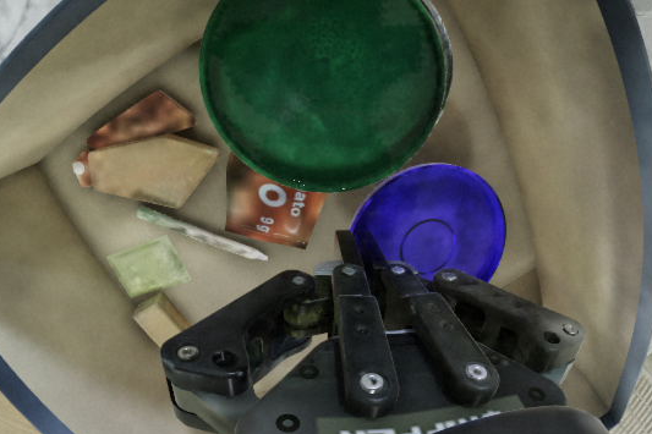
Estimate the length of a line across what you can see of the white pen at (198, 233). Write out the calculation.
Actual size ~ 8.1 cm
Endpoints: (138, 210), (267, 259)
Apparent size = sqrt((267 - 138)**2 + (259 - 210)**2) = 138 px
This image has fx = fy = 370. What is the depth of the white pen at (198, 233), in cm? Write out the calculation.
Depth = focal length * actual size / apparent size = 370 * 8.1 / 138 = 21.7 cm
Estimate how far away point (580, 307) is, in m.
0.176
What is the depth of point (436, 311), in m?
0.097
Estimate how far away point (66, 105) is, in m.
0.143
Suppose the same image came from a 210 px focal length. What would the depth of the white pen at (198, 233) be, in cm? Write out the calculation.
Depth = focal length * actual size / apparent size = 210 * 8.1 / 138 = 12.3 cm
